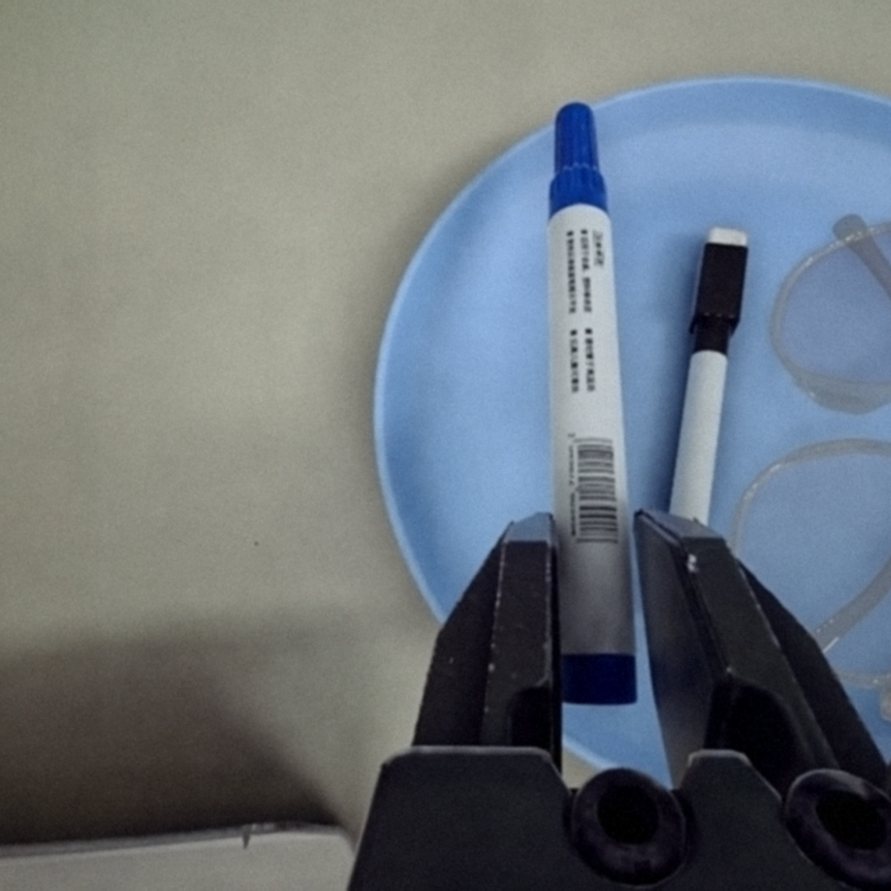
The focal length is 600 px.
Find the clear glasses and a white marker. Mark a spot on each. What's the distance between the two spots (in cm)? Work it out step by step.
Clear glasses: at (880, 624), depth ≈ 12.7 cm
White marker: at (604, 680), depth ≈ 9.2 cm
Offset across the image ≈ 6.4 cm
Depth offset = 12.7 − 9.2 = 3.5 cm
Total distance = √(offset across the image² + depth offset²) = √(6.4² + 3.5²) = 7.3 cm
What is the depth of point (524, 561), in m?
0.075
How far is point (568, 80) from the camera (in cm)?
21.0
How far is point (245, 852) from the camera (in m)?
0.136
